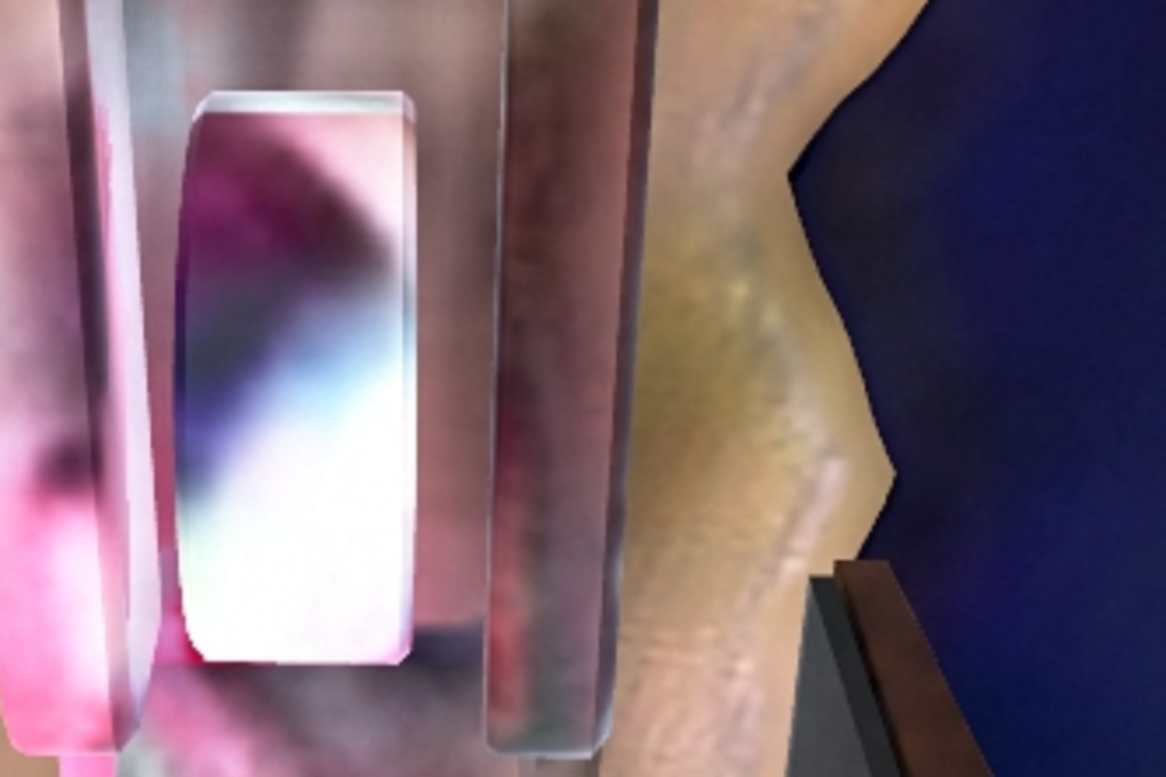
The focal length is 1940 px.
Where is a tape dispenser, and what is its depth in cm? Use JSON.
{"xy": [320, 579], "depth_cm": 14.7}
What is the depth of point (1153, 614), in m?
0.23
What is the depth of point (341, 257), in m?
0.14
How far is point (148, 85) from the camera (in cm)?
18.0
